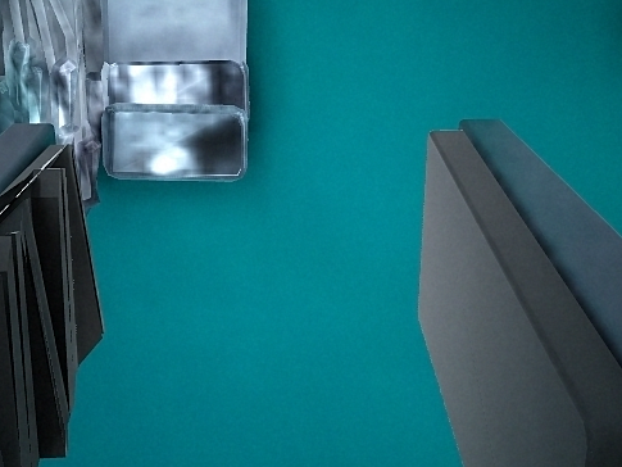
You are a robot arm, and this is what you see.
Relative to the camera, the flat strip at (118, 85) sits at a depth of 150 mm.
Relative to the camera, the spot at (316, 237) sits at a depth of 169 mm.
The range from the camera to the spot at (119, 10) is 146 mm.
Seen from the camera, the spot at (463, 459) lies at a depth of 69 mm.
